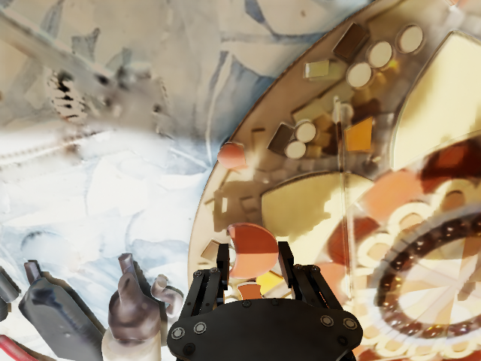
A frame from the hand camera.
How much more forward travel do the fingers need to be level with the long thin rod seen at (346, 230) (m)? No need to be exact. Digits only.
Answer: 0.02
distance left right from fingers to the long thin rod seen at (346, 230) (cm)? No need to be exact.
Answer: 8 to the right
